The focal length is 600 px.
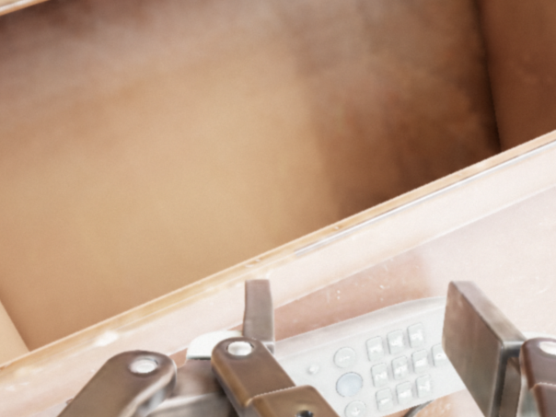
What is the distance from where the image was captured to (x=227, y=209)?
372 mm

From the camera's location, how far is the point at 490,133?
0.41 m

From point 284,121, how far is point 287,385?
270 millimetres

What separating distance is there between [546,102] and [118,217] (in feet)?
0.85

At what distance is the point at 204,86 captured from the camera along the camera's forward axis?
1.133 ft

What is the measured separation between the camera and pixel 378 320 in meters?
0.25

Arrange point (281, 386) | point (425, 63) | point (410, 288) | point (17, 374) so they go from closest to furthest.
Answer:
point (281, 386) < point (17, 374) < point (410, 288) < point (425, 63)

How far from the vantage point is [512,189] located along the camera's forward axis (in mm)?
251

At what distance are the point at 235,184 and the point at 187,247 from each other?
0.05 m

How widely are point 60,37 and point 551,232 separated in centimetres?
26.9

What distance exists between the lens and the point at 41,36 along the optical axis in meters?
0.31

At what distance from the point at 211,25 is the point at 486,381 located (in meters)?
0.26

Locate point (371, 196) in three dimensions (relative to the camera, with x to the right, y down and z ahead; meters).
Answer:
(0.062, -0.008, 0.397)

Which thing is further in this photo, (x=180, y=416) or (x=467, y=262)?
(x=467, y=262)

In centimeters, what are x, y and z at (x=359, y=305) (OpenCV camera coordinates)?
(3.7, 4.4, 27.4)

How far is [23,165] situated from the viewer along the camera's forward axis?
1.084 ft

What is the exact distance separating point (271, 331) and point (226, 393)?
25mm

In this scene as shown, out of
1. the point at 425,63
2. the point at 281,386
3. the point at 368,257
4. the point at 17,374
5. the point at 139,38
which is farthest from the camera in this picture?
the point at 425,63

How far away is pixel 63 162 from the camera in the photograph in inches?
13.23

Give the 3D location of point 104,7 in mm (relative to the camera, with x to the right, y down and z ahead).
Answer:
(-92, -106, 318)

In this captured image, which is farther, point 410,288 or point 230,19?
point 230,19

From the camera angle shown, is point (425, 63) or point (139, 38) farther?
point (425, 63)

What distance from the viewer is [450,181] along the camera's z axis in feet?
0.78
